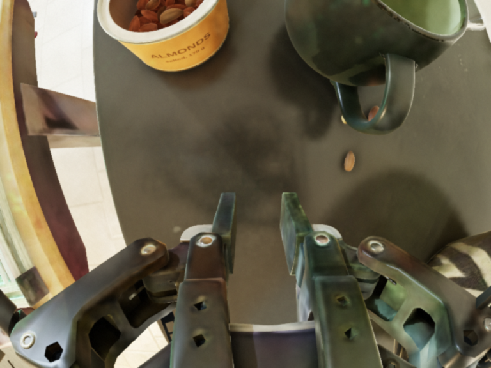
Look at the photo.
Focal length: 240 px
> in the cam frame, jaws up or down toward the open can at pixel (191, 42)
up
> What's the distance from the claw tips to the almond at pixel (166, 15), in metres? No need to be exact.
0.15 m
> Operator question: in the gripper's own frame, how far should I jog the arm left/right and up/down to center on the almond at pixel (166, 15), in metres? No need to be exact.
0.06 m to the left / 0.12 m up
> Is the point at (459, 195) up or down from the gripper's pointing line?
down
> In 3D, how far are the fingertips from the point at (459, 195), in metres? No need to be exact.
0.25 m
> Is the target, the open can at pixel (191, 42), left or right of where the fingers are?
left
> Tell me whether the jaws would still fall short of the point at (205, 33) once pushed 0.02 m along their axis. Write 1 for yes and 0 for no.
1
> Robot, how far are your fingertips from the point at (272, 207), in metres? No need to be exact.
0.07 m
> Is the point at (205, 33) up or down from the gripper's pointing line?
up
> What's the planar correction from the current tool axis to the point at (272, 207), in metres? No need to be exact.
0.02 m to the right / 0.03 m down
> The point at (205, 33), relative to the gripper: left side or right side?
left
